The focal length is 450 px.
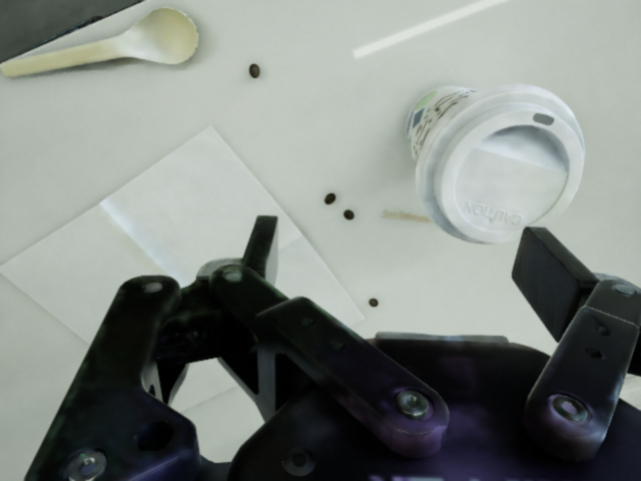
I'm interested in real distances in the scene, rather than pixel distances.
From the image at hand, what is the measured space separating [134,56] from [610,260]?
1.437ft

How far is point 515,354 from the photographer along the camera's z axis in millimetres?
95

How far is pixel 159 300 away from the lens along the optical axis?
0.102m

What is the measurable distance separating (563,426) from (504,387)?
0.016 m

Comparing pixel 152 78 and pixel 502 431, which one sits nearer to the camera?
pixel 502 431

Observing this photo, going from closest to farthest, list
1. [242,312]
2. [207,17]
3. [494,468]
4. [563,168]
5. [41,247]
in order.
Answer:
[494,468], [242,312], [563,168], [207,17], [41,247]

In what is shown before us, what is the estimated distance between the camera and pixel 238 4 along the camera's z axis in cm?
30.6

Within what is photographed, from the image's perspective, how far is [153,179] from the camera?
363 millimetres

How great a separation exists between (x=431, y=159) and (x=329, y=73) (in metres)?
0.131

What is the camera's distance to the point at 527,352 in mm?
95

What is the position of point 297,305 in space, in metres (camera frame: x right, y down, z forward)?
(-0.005, 0.014, 0.095)

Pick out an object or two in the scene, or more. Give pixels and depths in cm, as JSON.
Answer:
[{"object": "spoon", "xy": [172, 43], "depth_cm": 31.5}, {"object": "white plastic lid", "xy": [488, 185], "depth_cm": 23.8}, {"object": "wooden stir stick", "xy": [406, 214], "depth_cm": 38.5}]

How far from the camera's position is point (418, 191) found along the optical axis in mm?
255

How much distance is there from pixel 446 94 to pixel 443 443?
0.260 metres

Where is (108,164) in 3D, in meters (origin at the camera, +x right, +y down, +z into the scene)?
(-0.170, -0.061, 0.358)

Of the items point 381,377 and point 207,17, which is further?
point 207,17

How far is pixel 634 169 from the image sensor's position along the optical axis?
14.68 inches

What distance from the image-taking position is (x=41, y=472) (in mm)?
64
